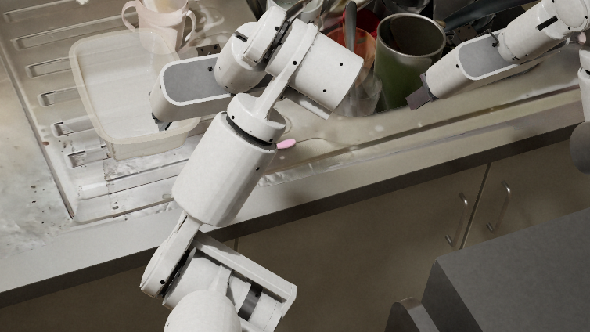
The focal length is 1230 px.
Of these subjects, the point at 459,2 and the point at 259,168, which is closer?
the point at 259,168

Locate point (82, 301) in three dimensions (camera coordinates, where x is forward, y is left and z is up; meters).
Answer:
(1.771, 0.305, -0.195)

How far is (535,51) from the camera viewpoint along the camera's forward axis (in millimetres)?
1429

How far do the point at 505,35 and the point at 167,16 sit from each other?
1.994 feet

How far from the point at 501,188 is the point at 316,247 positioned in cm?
33.3

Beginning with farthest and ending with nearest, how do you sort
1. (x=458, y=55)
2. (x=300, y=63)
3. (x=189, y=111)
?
(x=458, y=55), (x=189, y=111), (x=300, y=63)

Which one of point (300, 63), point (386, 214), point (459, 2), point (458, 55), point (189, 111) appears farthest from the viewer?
point (459, 2)

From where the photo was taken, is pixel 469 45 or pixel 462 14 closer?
pixel 469 45

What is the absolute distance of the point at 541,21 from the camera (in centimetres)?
138.7

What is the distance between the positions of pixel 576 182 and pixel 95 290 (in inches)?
33.55

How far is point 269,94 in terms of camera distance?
1.181m

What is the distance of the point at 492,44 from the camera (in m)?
1.517

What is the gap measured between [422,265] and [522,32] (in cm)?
75.5

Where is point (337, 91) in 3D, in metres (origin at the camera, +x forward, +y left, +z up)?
(1.171, -0.041, 0.071)

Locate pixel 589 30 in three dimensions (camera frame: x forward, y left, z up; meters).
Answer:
(1.407, -0.336, 0.155)

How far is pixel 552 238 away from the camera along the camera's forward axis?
106.6cm

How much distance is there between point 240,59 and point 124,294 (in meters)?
0.684

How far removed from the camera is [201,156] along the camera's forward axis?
1.209 meters

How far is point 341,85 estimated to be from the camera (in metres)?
1.169

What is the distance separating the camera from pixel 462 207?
2.013m

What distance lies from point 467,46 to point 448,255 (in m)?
0.481

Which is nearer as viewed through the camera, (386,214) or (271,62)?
(271,62)

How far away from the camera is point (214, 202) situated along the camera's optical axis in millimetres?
1211
